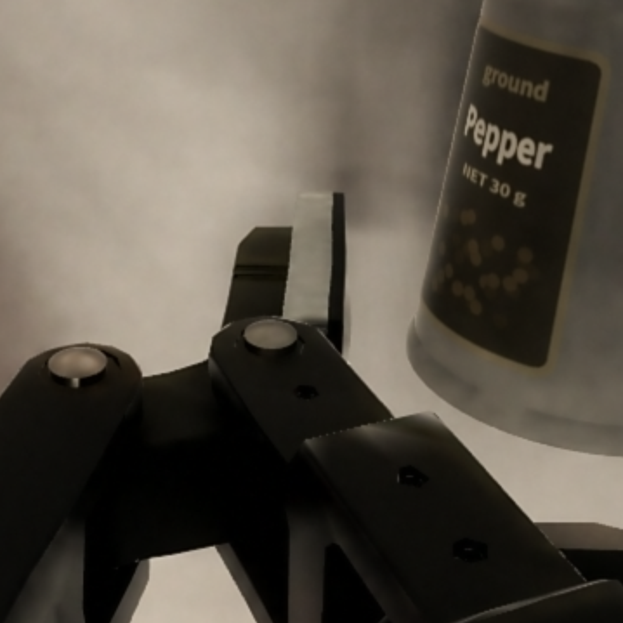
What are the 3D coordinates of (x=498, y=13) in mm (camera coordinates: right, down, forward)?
(22, -34, 139)

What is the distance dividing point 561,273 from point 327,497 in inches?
2.07

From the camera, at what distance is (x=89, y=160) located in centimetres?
17.7

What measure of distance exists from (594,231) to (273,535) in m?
0.048

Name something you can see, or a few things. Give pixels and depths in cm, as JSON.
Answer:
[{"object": "grey cylindrical shaker", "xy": [611, 309], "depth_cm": 13.8}]

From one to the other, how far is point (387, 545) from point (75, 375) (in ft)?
0.129

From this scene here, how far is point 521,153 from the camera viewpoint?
138 millimetres

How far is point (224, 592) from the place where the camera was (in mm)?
214

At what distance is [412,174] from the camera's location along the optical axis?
0.177m

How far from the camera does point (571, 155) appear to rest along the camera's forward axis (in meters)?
0.134

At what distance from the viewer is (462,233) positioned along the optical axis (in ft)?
0.483

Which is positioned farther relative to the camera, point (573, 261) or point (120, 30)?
point (120, 30)

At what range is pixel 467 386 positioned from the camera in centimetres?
14.9

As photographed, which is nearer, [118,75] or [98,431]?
[98,431]

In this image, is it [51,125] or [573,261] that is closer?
[573,261]

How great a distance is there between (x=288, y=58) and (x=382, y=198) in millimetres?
25

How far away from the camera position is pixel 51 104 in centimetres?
17.3

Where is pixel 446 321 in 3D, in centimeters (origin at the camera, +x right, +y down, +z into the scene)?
(1.7, 0.1, 15.1)
